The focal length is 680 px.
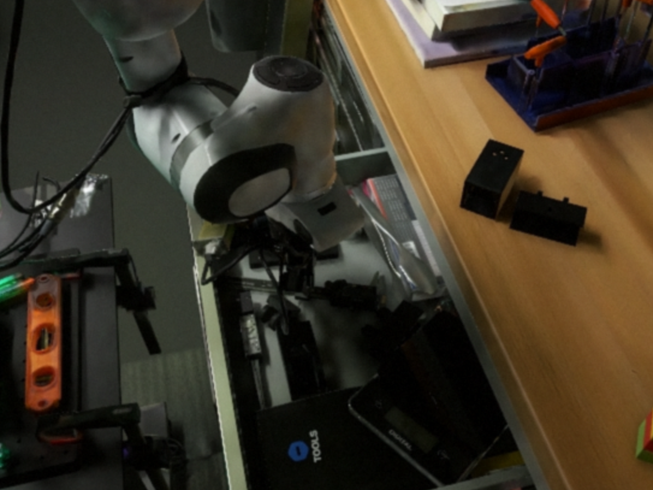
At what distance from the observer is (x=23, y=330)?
845 mm

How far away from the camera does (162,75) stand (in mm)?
650

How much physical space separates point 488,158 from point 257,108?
310mm

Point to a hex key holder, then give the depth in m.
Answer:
(594, 84), 0.926 m

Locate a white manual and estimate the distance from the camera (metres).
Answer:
[484,9], 0.953 metres

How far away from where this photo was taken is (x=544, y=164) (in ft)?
2.818

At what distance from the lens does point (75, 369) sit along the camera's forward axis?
2.665 feet

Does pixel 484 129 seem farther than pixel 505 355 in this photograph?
Yes

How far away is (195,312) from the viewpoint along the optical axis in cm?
185.3

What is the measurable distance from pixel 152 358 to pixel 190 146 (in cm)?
123.9

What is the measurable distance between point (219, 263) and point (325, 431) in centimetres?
30.5

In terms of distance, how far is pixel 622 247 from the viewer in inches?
30.39

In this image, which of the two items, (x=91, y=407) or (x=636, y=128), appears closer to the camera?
(x=91, y=407)

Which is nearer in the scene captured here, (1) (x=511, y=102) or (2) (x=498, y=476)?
(2) (x=498, y=476)

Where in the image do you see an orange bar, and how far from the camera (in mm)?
(39, 365), 796 mm

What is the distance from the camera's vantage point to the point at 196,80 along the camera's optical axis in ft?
2.187

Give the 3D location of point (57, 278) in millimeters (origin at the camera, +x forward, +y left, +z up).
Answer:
(873, 345, -43)

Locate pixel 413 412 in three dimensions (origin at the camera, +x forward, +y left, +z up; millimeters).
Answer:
(770, -97, -187)

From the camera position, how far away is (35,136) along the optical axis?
2320 mm

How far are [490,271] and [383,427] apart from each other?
20.8 centimetres
